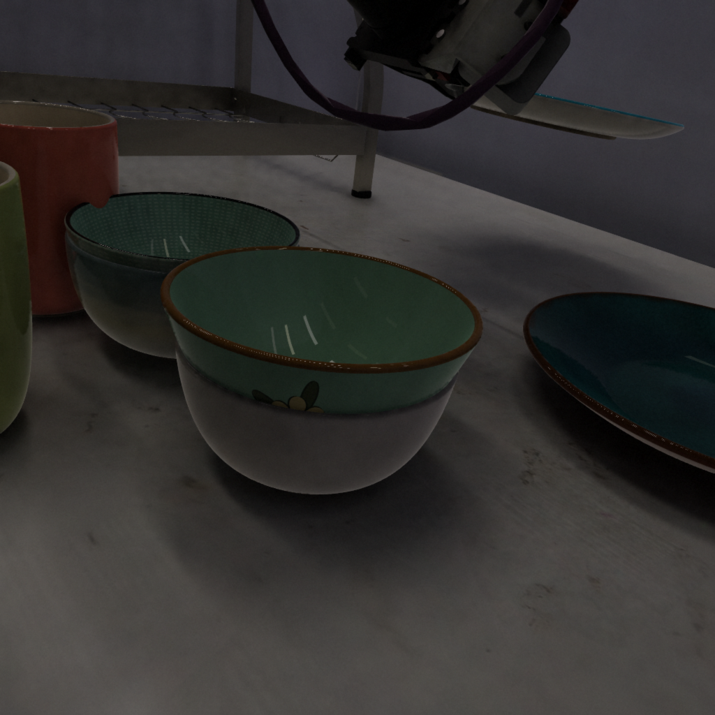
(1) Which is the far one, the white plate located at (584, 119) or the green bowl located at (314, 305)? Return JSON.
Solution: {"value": "white plate"}
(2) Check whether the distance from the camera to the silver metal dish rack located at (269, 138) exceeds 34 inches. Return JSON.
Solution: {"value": false}
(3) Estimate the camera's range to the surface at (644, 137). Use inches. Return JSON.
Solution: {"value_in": 18.2}
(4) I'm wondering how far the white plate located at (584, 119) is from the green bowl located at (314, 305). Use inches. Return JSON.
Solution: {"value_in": 10.1}
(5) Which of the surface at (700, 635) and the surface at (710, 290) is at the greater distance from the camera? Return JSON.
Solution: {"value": "surface at (710, 290)"}
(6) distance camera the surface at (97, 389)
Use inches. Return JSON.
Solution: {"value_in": 11.6}
